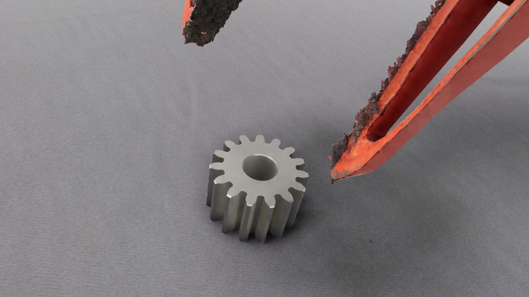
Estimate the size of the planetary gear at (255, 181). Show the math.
Real span ≈ 4.4 cm
Edge pixels: (239, 240), (266, 143)
Span in the image = √((266 − 239)² + (240 − 143)²) = 101 px
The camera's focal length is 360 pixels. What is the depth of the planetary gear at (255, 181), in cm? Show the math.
Distance = focal length × real span / span in the image = 360 × 4.4 / 101 = 15.7 cm
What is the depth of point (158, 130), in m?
0.196
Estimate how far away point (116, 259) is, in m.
0.139
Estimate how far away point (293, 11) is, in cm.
35.7
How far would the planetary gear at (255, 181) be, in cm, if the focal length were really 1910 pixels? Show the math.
Distance = focal length × real span / span in the image = 1910 × 4.4 / 101 = 83.2 cm
